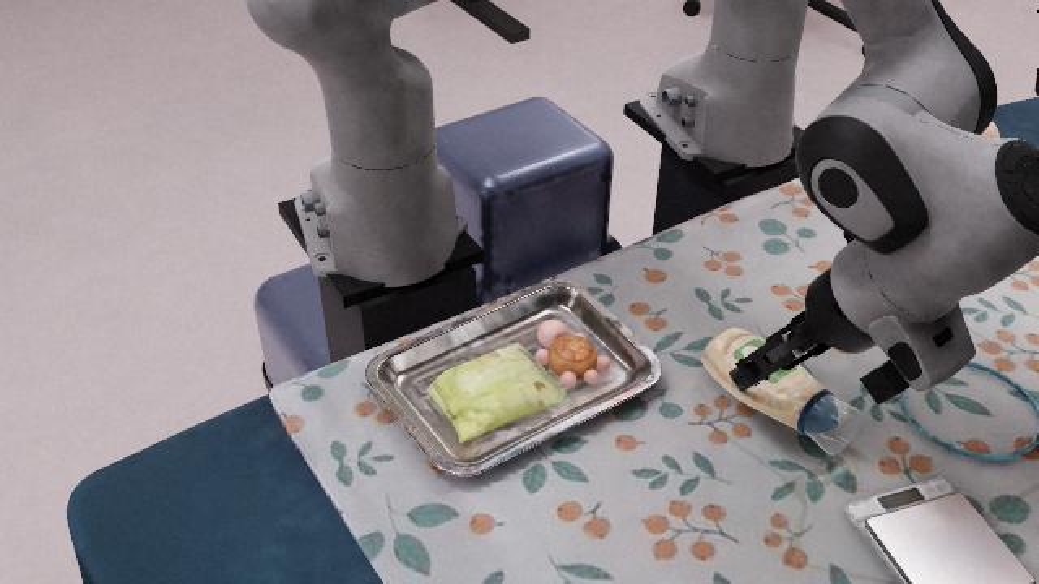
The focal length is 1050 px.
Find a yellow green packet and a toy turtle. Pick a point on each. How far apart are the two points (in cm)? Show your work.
Yellow green packet: at (487, 401), depth ≈ 99.8 cm
Toy turtle: at (564, 360), depth ≈ 102.7 cm
Offset in the image plane ≈ 8.3 cm
Depth offset = 102.7 - 99.8 = 2.9 cm
Total distance = √(offset in the image plane² + depth offset²) = √(8.3² + 2.9²) = 8.8 cm
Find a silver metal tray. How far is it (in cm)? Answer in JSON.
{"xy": [560, 299], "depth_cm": 112.6}
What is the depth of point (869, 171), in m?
0.73
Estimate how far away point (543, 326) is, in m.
1.06
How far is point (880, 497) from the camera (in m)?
0.92
